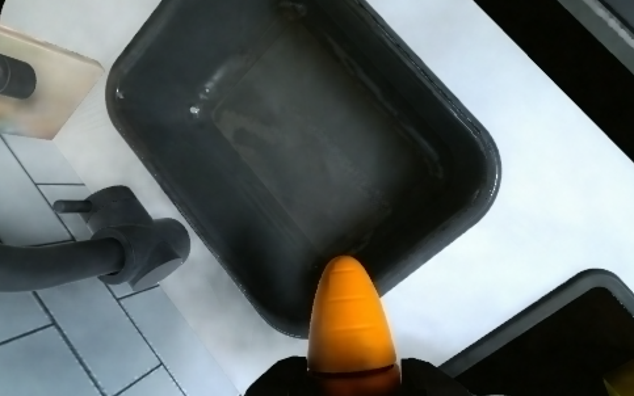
Query: Is the orange toy carrot located at (336, 324) nearer the camera than the tap lever located at (112, 192), or is it the reverse?
Result: The orange toy carrot.
Query: Estimate the distance between the camera and the surface at (352, 8).
Result: 198 mm.
Query: Estimate how far the orange toy carrot located at (336, 324) lies from the tap lever located at (112, 192) in the physical scene.
Result: 172 mm.
Query: Farther one, the surface at (250, 169) or the surface at (595, 316)?
Result: The surface at (250, 169).
Query: Check whether the distance from the camera to the surface at (159, 146) exceeds 100 mm.
Result: Yes.
